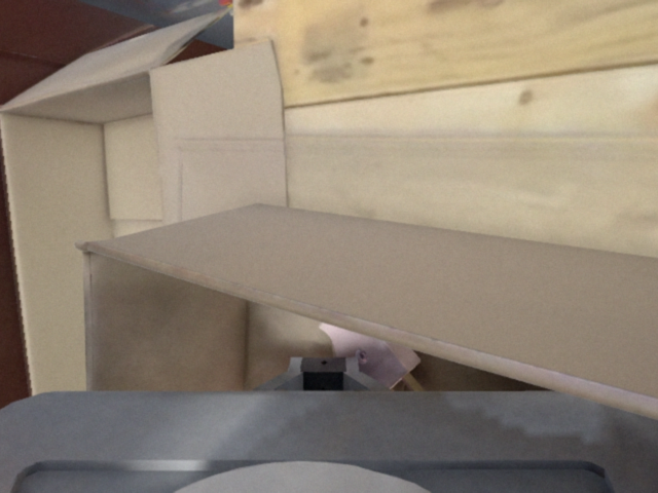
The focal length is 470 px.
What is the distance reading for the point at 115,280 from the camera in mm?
193

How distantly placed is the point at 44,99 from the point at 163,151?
145mm

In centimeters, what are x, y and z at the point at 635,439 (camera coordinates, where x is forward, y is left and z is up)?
(12.2, -8.2, -5.1)

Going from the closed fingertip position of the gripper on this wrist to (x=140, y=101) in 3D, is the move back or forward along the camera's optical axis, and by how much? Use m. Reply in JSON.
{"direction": "forward", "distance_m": 0.165}

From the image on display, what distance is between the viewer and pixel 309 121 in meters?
0.23

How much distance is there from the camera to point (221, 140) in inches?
10.38

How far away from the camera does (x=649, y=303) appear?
11.5 centimetres

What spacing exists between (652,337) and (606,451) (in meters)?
0.04

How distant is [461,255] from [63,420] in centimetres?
13.3

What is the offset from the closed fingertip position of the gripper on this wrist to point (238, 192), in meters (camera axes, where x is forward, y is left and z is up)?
(0.054, 0.049, 0.086)

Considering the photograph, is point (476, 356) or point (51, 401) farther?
point (51, 401)

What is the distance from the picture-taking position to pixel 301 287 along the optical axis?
0.13m

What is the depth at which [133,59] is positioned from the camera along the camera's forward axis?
1.114 feet

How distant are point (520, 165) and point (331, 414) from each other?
11.6 cm

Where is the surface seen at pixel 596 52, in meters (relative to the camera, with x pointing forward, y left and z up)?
(0.160, -0.093, 0.068)

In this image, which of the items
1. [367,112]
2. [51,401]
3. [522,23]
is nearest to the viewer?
[51,401]

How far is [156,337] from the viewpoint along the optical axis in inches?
8.45

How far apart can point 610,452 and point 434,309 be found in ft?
0.20

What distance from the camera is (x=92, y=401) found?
14.8 centimetres

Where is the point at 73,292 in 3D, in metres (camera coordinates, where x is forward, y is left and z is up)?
(0.453, 0.246, -0.044)

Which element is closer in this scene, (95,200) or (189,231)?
(189,231)

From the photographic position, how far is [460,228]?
0.639ft

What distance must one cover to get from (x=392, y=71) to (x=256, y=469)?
176mm

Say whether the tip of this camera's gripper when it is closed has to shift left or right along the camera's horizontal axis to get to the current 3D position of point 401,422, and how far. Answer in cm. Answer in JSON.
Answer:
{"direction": "right", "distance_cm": 2.3}

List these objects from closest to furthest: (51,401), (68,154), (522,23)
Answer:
(51,401)
(522,23)
(68,154)

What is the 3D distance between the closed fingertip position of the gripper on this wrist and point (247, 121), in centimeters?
13.8
